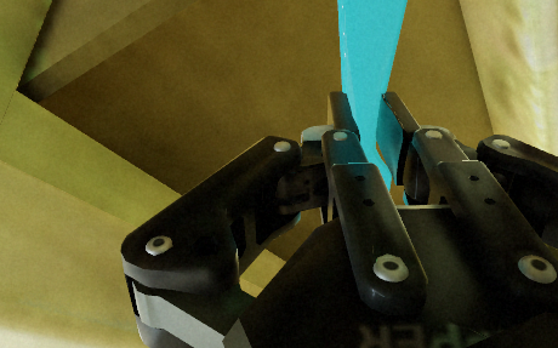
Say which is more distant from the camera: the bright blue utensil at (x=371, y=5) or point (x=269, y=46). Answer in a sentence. Looking at the bright blue utensil at (x=371, y=5) and point (x=269, y=46), the one further back is point (x=269, y=46).
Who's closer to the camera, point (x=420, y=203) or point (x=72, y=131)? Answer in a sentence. The nearer to the camera, of point (x=420, y=203) and point (x=72, y=131), is point (x=420, y=203).
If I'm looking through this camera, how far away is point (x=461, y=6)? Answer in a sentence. From the look of it, point (x=461, y=6) is 28.5 centimetres from the camera.
